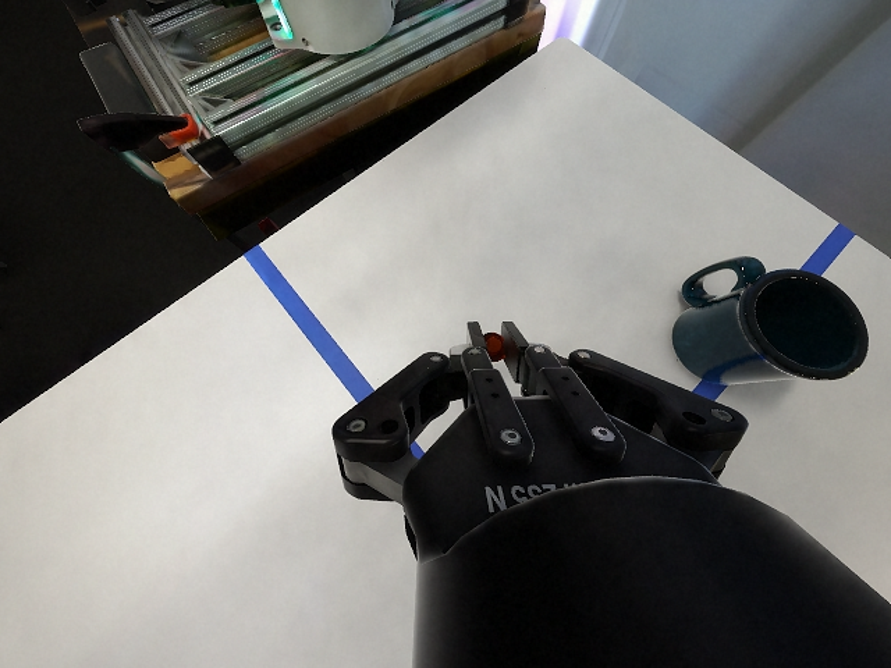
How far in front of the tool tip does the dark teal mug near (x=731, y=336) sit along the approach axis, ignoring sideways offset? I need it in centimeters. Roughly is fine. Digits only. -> 7
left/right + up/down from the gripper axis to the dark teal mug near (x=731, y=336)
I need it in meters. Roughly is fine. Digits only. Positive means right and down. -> +0.24, +0.04
